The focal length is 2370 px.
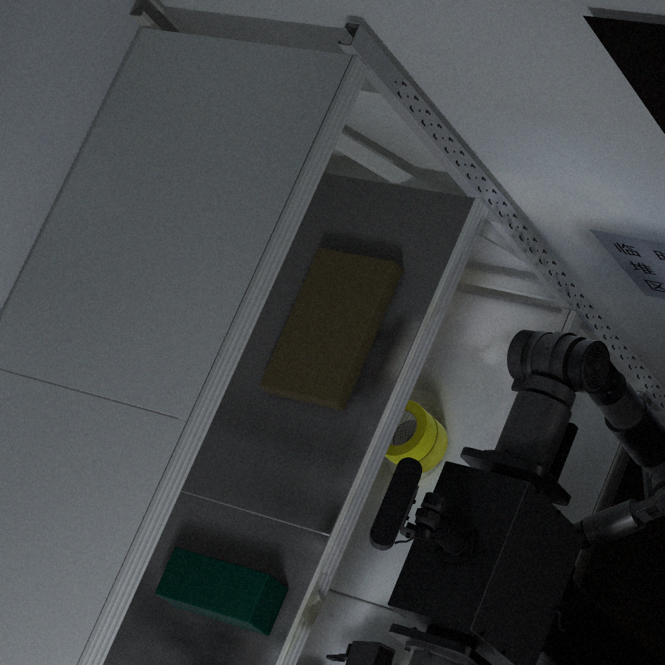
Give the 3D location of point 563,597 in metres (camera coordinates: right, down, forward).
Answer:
(0.405, 0.466, 4.164)

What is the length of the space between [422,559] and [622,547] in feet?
5.699

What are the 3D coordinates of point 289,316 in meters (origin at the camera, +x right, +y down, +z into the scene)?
(-0.081, -0.030, 4.529)

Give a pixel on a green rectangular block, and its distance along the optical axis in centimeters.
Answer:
(258, 599), 422.8 centimeters

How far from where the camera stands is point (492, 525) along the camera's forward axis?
398.5 centimetres

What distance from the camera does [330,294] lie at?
4.507 meters

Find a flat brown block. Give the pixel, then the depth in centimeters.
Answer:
[337, 282], 451.2 centimeters

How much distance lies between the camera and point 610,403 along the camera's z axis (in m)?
4.169

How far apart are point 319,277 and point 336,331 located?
0.435 feet

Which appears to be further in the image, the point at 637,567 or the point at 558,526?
the point at 637,567

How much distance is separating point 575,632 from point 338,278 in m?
0.812

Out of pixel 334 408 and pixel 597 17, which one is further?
pixel 334 408

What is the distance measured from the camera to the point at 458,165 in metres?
4.410

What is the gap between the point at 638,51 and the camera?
12.287 ft

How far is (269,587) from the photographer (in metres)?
4.250

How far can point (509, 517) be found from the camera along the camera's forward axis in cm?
397.6

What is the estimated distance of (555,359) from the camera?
413.5cm

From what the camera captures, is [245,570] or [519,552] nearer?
[519,552]

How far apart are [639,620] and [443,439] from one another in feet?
3.193
